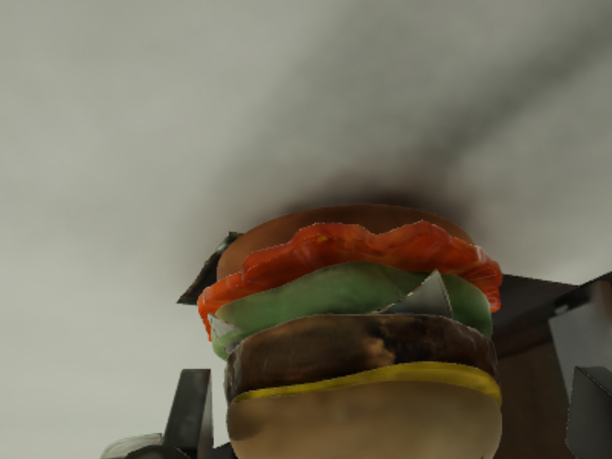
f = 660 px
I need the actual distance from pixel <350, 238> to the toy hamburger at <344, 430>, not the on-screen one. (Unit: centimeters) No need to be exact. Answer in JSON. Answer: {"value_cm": 4}
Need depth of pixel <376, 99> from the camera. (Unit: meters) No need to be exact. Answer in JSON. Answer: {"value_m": 0.12}
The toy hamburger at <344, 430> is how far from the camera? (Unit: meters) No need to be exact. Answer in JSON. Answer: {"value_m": 0.13}
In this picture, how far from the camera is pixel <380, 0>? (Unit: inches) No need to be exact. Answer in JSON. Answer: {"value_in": 4}
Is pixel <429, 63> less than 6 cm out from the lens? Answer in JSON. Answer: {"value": false}
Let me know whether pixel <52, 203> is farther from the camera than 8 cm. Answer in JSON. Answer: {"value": true}
